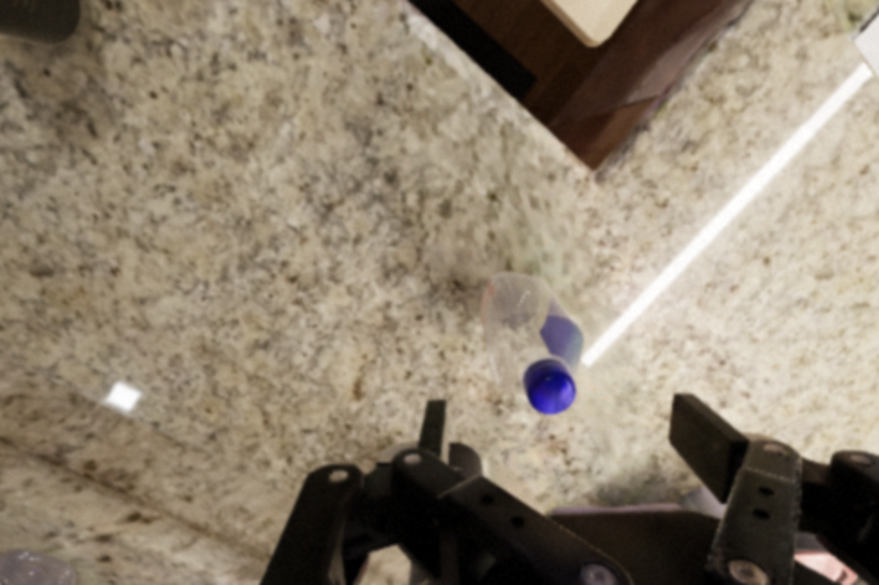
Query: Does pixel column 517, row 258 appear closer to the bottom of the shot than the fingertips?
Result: no
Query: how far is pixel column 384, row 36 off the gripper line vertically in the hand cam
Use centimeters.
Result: up 20.9
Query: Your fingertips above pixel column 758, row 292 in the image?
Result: no
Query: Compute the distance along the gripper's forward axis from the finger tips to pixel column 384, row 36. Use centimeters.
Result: 21.7
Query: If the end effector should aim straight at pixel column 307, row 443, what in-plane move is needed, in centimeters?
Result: left 21.4, then down 17.0
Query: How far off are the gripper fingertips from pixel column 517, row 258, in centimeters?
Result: 24.5
